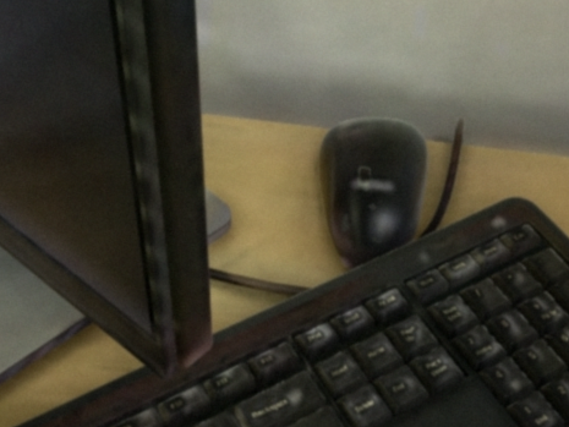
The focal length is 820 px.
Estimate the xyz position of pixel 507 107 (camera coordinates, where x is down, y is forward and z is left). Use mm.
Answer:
(-72, 561, -150)

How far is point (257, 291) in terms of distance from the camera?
1.390ft

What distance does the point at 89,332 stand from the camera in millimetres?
407

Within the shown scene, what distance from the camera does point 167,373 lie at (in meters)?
0.18

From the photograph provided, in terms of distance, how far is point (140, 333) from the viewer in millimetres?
183

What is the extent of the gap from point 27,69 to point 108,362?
10.28 inches

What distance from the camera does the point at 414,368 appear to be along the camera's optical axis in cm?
36.2

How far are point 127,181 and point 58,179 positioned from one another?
0.03m

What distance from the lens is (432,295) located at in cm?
38.9

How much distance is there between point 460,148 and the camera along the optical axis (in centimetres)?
49.0

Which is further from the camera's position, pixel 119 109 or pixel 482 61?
pixel 482 61

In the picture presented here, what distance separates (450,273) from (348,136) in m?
0.10

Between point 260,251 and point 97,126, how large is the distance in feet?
0.97

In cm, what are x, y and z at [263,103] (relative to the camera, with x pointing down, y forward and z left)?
(-8.1, 60.2, 1.6)

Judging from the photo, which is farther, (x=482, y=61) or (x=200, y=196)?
(x=482, y=61)

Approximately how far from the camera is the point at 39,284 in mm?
418
